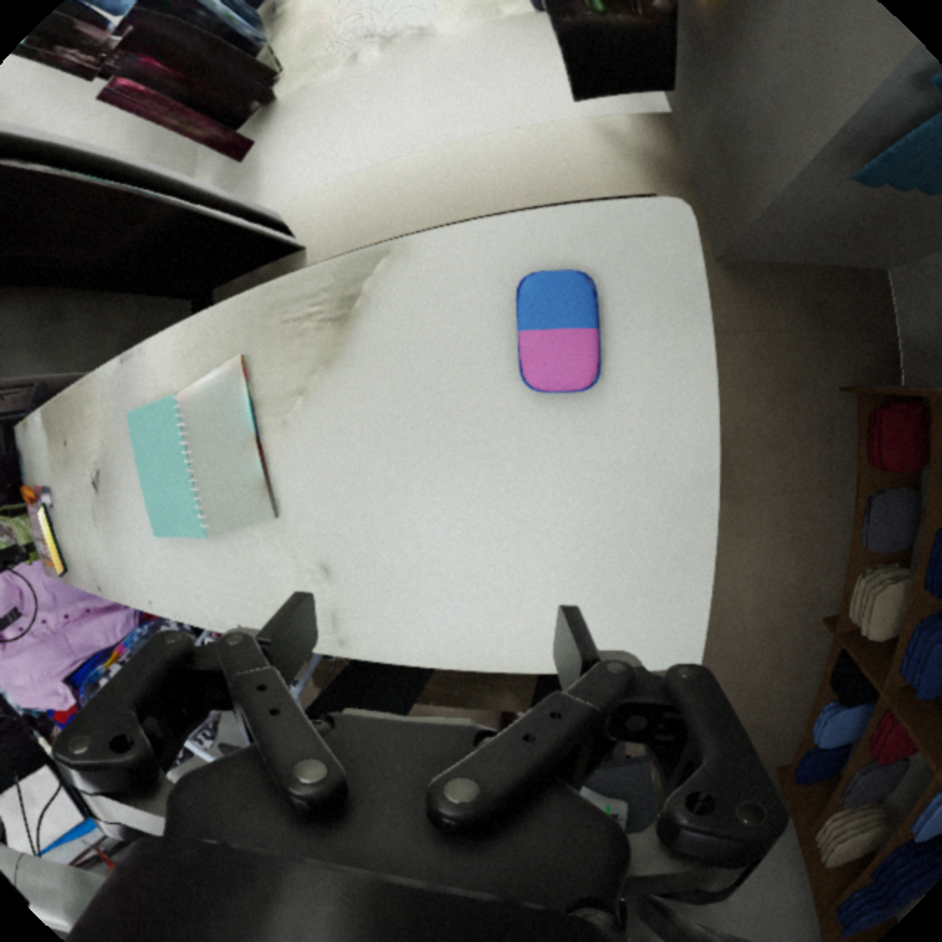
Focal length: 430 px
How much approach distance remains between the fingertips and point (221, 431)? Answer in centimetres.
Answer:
25.7 centimetres
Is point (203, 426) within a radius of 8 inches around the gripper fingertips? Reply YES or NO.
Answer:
NO
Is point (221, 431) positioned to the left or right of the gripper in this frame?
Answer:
left
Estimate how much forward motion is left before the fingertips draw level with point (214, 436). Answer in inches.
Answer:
10.3 inches
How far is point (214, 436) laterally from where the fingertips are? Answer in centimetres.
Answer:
left: 27.3 centimetres
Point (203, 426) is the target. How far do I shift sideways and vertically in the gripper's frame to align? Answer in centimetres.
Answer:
left: 29.1 centimetres, then up: 6.4 centimetres
